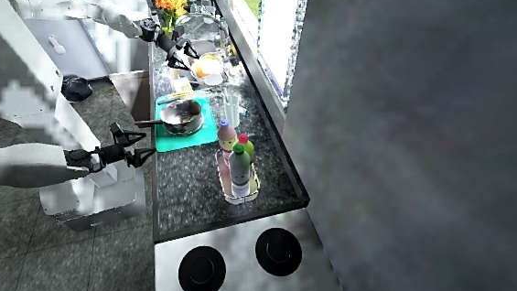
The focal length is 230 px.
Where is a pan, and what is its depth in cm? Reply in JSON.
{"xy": [176, 113], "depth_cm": 114.7}
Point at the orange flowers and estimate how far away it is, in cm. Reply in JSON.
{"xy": [166, 10], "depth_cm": 154.8}
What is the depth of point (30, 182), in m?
0.600
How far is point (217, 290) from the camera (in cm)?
68.1
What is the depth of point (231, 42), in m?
1.493
